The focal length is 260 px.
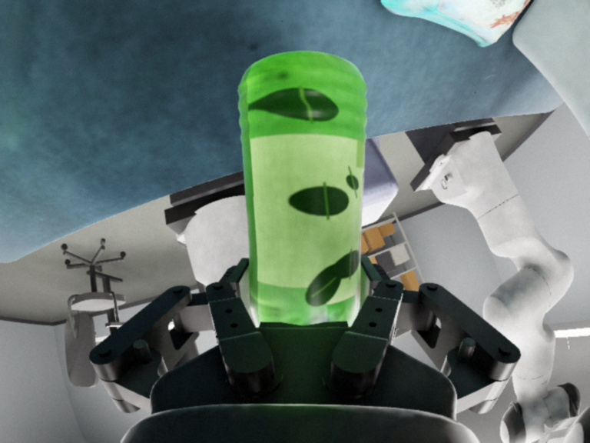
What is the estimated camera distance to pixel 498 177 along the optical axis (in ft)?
1.220

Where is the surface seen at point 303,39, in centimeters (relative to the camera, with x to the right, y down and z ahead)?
(0.7, -14.7, 17.1)

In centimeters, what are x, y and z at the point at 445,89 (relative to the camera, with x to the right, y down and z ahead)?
(20.4, -17.9, 27.5)

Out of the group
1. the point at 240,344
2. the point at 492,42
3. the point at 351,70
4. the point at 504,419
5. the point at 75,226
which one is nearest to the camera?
the point at 240,344

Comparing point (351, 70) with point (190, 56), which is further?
point (190, 56)

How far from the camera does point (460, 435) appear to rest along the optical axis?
2.1 cm

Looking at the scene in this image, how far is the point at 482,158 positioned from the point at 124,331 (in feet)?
1.798

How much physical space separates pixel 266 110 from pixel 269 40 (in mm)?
119

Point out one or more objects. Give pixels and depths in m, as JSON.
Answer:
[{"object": "green drink bottle", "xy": [319, 139], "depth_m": 0.095}]

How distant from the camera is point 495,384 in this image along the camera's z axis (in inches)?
1.93

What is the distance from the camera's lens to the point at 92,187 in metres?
0.229

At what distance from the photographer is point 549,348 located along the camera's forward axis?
28.6cm

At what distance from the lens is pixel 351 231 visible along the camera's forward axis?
0.112 m

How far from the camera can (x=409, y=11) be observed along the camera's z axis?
0.442 feet

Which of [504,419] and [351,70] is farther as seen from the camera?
[504,419]

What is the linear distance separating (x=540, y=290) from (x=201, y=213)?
1.924 feet

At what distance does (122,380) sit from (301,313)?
7.9 cm

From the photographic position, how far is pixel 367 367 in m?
0.051
